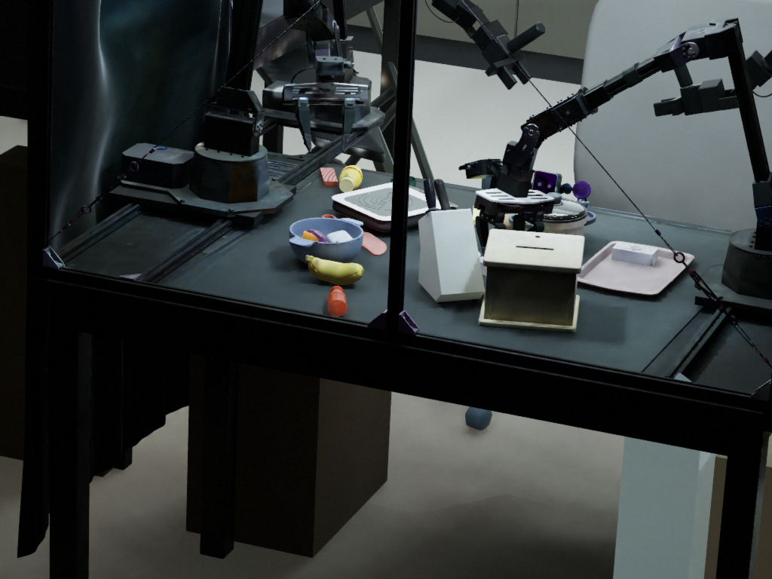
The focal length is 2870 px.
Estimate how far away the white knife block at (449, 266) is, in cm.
459.2
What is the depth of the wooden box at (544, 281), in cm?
443.3
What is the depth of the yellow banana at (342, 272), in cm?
464.4
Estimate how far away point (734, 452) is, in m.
4.237
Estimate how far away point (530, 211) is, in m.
4.643
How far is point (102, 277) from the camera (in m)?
4.535
